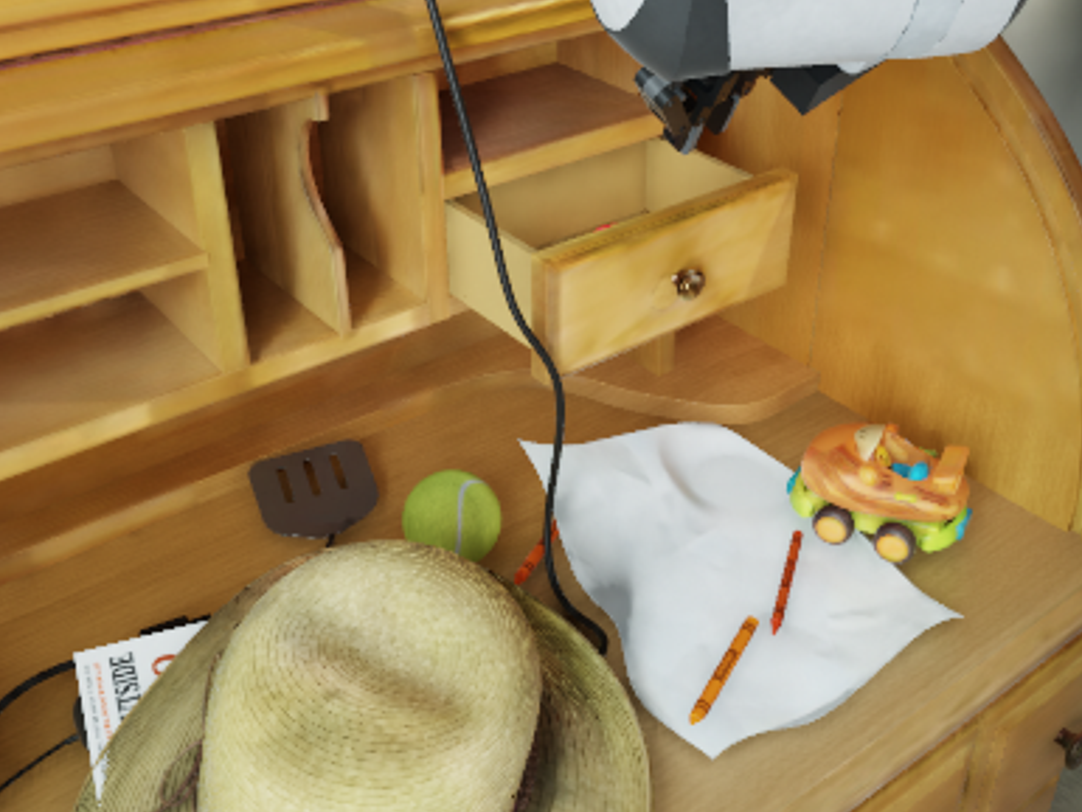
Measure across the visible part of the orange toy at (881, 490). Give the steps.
True size ≈ 12.2 cm
Edge pixels: (801, 466), (971, 518)
Apparent size = √((971 − 801)² + (518 − 466)²) = 178 px
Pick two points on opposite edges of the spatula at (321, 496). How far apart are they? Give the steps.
True size ≈ 8.3 cm
Edge pixels: (261, 512), (376, 483)
Apparent size = √((376 − 261)² + (512 − 483)²) = 119 px
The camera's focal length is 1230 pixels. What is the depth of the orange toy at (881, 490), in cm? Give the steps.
Distance from the camera = focal length × true size / apparent size = 1230 × 12.2 / 178 = 84.3 cm
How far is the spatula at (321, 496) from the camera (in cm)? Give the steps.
Distance from the camera = focal length × true size / apparent size = 1230 × 8.3 / 119 = 85.8 cm
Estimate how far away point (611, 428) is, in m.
0.978
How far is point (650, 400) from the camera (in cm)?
98.9
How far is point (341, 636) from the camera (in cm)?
60.8
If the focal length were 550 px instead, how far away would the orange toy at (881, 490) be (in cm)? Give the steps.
Distance from the camera = focal length × true size / apparent size = 550 × 12.2 / 178 = 37.7 cm
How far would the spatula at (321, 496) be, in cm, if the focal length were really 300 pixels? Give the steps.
Distance from the camera = focal length × true size / apparent size = 300 × 8.3 / 119 = 20.9 cm
